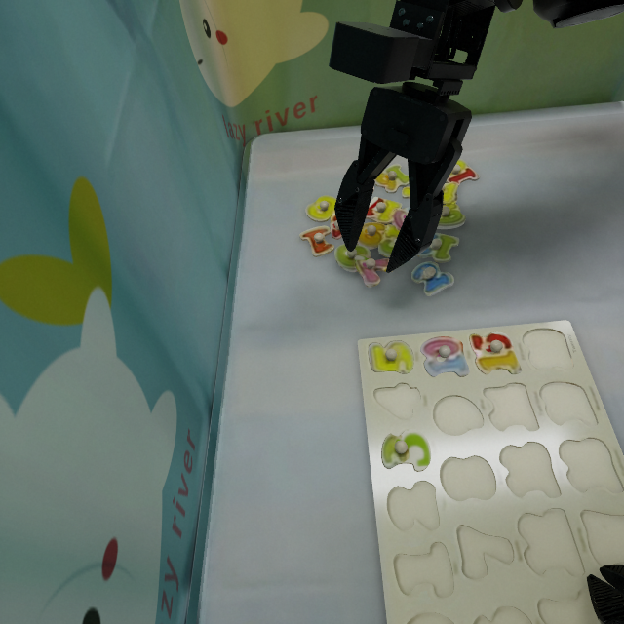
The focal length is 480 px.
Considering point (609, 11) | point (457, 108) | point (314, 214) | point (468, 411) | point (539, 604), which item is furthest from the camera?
point (314, 214)

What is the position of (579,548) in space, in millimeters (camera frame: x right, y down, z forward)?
(214, 189, 384)

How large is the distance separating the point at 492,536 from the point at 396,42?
38.2 centimetres

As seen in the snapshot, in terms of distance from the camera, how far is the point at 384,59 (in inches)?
12.23

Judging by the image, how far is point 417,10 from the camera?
350 mm

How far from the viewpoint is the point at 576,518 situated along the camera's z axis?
1.298 feet

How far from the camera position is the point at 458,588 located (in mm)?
377

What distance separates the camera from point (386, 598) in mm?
379

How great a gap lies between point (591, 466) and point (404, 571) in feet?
0.614

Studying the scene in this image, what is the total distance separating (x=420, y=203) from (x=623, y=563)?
339 mm

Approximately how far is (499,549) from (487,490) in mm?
46

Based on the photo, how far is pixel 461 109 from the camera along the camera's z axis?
421 mm

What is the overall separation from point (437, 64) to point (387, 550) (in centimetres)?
39.0

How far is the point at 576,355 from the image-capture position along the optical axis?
18.64 inches

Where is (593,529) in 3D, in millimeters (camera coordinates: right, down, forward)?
(230, 178, 392)

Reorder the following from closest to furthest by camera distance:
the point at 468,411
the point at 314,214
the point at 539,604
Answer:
the point at 539,604, the point at 468,411, the point at 314,214

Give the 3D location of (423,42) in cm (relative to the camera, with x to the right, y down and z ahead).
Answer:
(7.9, -19.2, 34.1)

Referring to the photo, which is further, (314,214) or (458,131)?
(314,214)

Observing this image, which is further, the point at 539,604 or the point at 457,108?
the point at 457,108

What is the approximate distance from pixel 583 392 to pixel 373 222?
29.8 centimetres

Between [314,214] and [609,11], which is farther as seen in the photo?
[314,214]

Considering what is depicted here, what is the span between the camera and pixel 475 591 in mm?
375

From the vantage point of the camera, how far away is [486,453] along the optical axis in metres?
0.431
